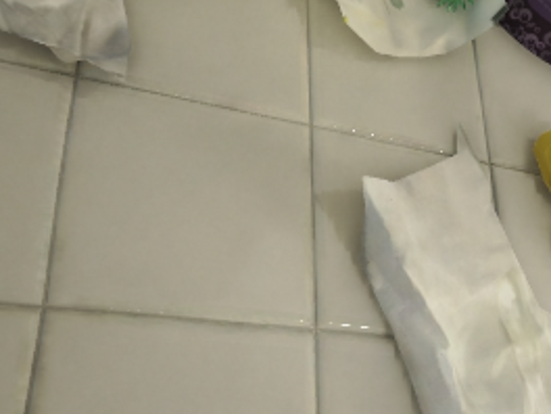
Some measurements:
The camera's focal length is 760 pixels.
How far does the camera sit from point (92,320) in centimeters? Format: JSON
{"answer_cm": 31.5}
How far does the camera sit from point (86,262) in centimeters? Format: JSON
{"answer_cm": 32.5}
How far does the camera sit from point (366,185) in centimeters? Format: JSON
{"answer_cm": 35.4}
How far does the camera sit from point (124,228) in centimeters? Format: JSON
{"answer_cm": 33.7}
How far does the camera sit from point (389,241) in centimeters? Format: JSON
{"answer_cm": 35.1}
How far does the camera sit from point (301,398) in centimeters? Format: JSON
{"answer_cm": 32.6}
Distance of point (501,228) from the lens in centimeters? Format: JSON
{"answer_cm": 40.3}
